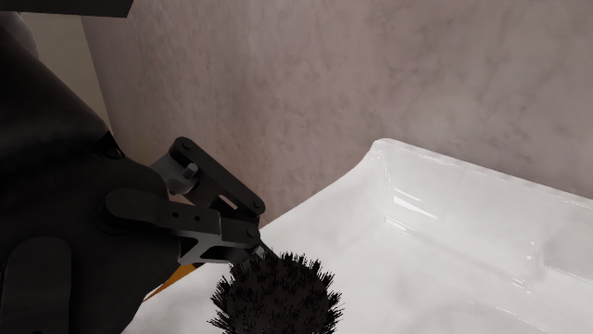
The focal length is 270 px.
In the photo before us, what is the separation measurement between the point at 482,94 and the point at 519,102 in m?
0.037

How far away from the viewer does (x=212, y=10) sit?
59.1 cm

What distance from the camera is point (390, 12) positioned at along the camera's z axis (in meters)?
0.354

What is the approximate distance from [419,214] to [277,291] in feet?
1.008

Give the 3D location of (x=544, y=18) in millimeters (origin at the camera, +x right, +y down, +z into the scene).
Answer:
(243, -146, 264)

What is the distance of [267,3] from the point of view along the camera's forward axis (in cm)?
48.5

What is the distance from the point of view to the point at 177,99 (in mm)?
838

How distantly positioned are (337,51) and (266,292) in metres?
0.417

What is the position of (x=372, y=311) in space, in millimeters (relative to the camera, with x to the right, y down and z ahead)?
(65, 122, 228)

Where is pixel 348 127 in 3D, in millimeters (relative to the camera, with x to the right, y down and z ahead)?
(88, -66, 454)

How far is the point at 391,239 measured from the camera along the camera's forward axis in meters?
0.312

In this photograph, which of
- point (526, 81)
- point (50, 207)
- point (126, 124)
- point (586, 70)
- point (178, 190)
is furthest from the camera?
point (126, 124)

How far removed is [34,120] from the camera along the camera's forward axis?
0.072 meters

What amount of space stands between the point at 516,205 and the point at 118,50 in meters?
1.282

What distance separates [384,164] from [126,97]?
1.179m

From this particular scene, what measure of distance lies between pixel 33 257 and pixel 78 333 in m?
0.024

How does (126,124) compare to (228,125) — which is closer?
(228,125)

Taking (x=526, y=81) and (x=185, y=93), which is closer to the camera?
(x=526, y=81)

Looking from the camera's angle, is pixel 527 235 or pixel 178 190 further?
pixel 527 235

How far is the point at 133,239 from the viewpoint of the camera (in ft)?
0.315

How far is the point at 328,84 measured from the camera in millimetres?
454

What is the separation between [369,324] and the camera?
0.218m

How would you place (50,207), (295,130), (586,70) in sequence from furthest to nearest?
(295,130), (586,70), (50,207)
